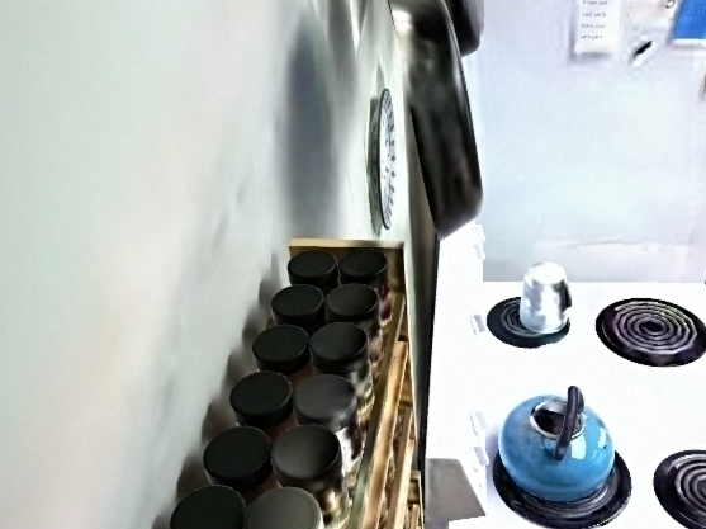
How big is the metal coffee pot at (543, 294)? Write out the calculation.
Real size ≈ 15.8 cm
Edge pixels: (541, 333), (552, 262)
Apparent size = √((552 - 541)² + (333 - 262)²) = 72 px
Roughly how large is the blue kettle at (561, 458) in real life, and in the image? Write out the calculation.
Real size ≈ 19.0 cm
Edge pixels: (531, 397), (582, 498)
Apparent size = √((582 - 531)² + (498 - 397)²) = 113 px
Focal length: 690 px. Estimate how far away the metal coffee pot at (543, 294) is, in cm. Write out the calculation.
Depth = focal length × real size / apparent size = 690 × 15.8 / 72 = 151.4 cm
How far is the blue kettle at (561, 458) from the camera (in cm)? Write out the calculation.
Depth = focal length × real size / apparent size = 690 × 19.0 / 113 = 116.0 cm
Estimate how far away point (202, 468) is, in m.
0.44
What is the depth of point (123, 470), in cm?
33.8
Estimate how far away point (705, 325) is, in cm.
151.6
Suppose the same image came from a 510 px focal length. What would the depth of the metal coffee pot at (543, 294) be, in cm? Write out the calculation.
Depth = focal length × real size / apparent size = 510 × 15.8 / 72 = 111.9 cm
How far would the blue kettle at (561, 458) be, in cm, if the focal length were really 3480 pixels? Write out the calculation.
Depth = focal length × real size / apparent size = 3480 × 19.0 / 113 = 585.1 cm
